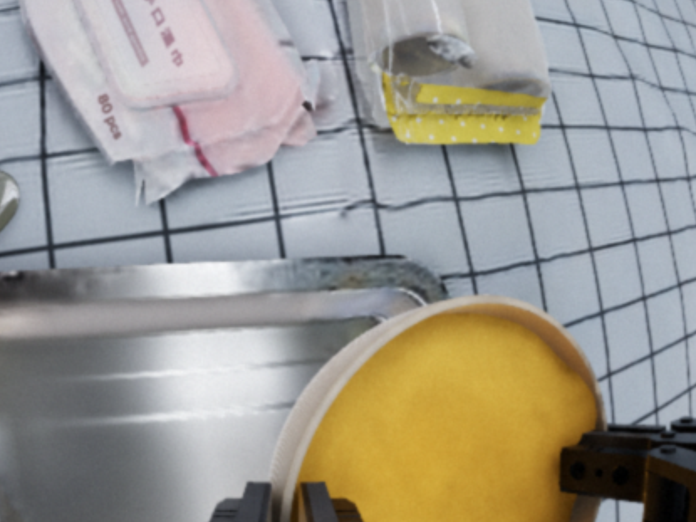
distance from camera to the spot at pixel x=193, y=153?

8.2 inches

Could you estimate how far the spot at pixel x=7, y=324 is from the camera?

6.8 inches

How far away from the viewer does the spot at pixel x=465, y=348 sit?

6.4 inches

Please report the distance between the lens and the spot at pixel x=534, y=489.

6.4 inches

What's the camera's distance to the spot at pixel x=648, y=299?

12.8 inches

